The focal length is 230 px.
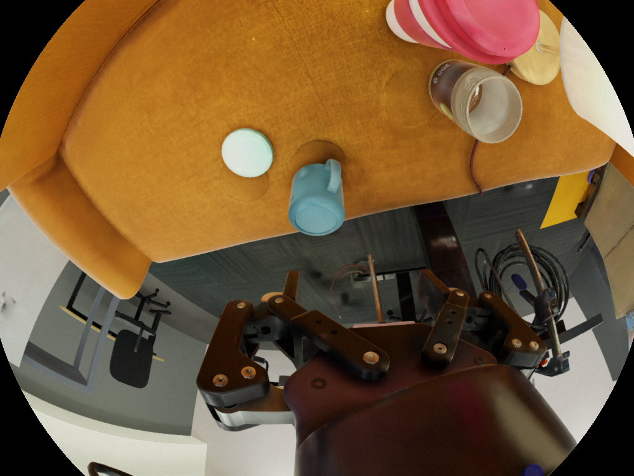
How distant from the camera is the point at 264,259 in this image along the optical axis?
1394 mm

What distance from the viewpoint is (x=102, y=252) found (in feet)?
1.544

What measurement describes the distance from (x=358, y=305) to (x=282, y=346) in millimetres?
1864

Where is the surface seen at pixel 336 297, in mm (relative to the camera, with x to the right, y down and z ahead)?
(152, 461, 1743)

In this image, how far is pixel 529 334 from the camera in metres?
0.065

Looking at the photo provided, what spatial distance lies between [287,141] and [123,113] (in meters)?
0.334

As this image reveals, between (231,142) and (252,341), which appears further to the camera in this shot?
(231,142)

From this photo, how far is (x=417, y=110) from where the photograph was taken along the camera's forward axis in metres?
0.264

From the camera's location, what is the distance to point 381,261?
1336mm

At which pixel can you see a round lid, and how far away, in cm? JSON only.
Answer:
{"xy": [243, 154], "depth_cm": 32.8}

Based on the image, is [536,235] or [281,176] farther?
[536,235]

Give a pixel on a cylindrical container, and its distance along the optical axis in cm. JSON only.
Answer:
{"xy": [488, 110], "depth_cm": 20.9}

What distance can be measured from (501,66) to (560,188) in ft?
4.024

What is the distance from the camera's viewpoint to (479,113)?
0.225 m

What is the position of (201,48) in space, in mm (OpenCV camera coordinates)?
(-159, -262, 210)

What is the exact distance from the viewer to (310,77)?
0.247 metres

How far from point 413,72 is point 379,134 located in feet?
0.348

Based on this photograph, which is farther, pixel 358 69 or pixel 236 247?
pixel 236 247

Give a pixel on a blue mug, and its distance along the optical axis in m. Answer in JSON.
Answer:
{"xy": [317, 188], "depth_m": 0.307}

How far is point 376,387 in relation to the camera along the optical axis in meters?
0.060
